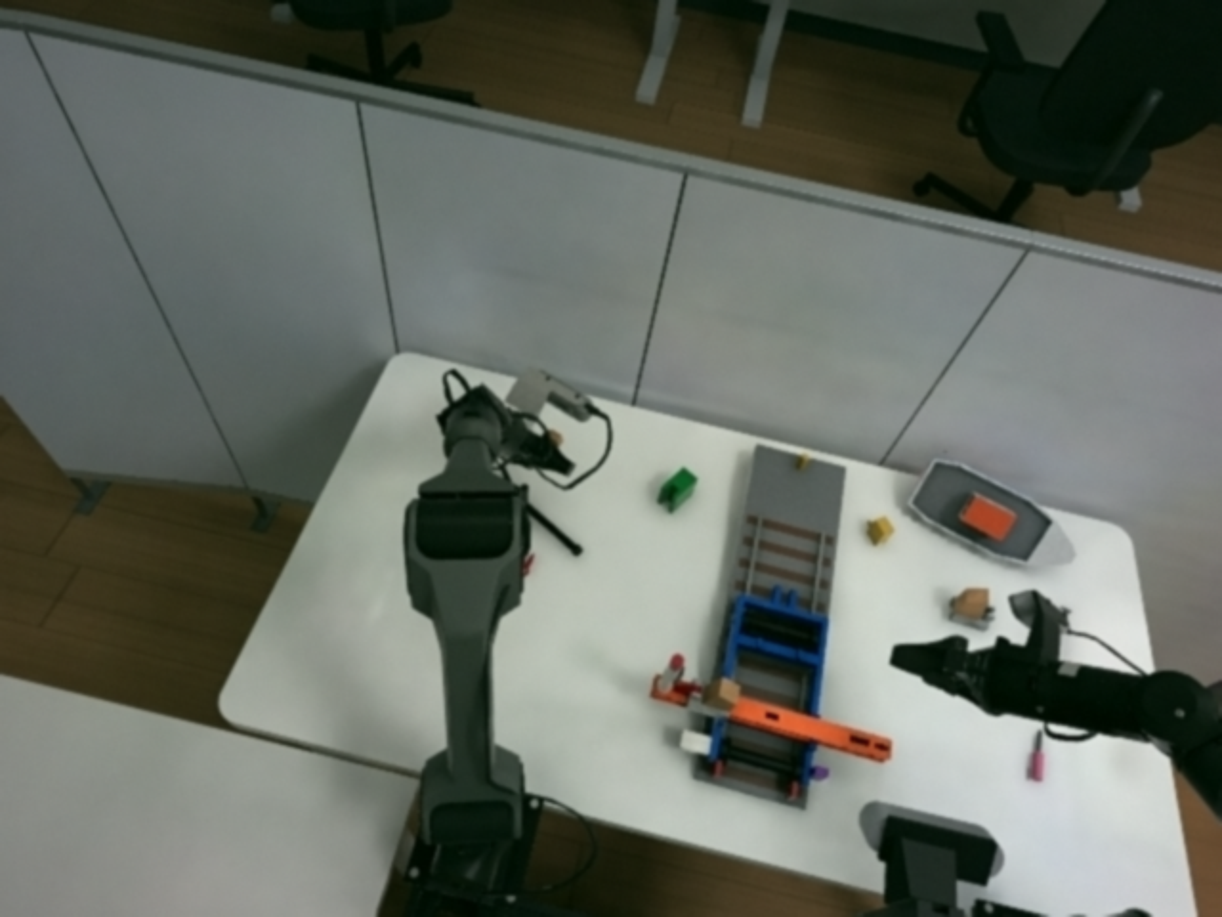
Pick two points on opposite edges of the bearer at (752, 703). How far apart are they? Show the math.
Real span ≈ 29.1 cm
Edges: (660, 674), (891, 747)
Span in the image = √((891 − 660)² + (747 − 674)²) = 242 px
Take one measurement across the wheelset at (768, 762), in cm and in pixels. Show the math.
Real span ≈ 10.2 cm
Edges: (718, 750), (803, 772)
Span in the image = √((803 − 718)² + (772 − 750)²) = 88 px
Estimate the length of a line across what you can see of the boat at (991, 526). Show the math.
Real span ≈ 9.8 cm
Edges: (981, 548), (1011, 487)
Span in the image = √((1011 − 981)² + (548 − 487)²) = 68 px
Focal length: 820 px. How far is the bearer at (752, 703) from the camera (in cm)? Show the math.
Distance = focal length × real span ÷ span in the image = 820 × 29.1 ÷ 242 = 98.6 cm
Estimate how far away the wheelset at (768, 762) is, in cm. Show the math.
Distance = focal length × real span ÷ span in the image = 820 × 10.2 ÷ 88 = 95.0 cm
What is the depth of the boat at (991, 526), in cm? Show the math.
Distance = focal length × real span ÷ span in the image = 820 × 9.8 ÷ 68 = 118.2 cm
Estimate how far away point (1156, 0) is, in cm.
182.6
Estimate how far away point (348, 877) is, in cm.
89.3
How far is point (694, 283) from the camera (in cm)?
108.7
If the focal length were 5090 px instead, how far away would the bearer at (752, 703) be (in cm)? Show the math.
Distance = focal length × real span ÷ span in the image = 5090 × 29.1 ÷ 242 = 612.1 cm
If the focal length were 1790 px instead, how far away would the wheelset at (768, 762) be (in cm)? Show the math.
Distance = focal length × real span ÷ span in the image = 1790 × 10.2 ÷ 88 = 207.5 cm
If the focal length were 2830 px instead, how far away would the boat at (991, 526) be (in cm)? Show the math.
Distance = focal length × real span ÷ span in the image = 2830 × 9.8 ÷ 68 = 407.9 cm
